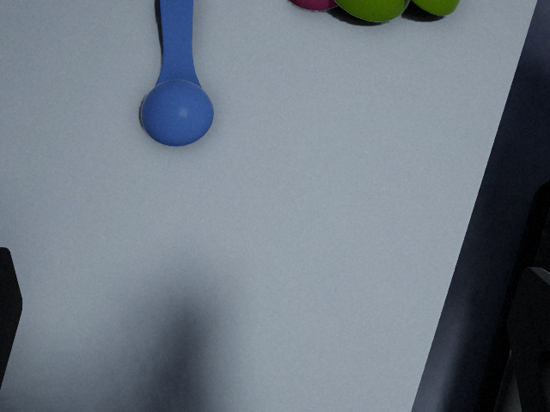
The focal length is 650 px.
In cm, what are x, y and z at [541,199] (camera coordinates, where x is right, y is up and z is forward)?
(42.6, 1.0, 101.7)

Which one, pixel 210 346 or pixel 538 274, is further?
pixel 210 346

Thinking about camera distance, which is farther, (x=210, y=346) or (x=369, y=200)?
(x=369, y=200)

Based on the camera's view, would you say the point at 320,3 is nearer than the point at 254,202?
No

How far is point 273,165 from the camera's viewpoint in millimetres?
291

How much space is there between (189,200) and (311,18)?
112 millimetres

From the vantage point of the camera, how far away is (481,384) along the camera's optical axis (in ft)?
3.09

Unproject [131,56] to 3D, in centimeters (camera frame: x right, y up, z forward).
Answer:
(-6.9, 7.2, 31.0)

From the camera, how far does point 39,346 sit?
0.26 meters

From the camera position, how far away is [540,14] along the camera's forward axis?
1.26 meters

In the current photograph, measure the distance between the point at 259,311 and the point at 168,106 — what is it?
9.7 cm

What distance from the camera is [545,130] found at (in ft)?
3.83

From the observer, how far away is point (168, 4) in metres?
0.31

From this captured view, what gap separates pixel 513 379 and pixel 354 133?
2.203 ft

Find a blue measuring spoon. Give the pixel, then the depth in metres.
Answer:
(176, 115), 0.284 metres

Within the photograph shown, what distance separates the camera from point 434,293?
271mm

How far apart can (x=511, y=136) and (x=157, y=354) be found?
40.83 inches

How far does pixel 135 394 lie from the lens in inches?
10.07
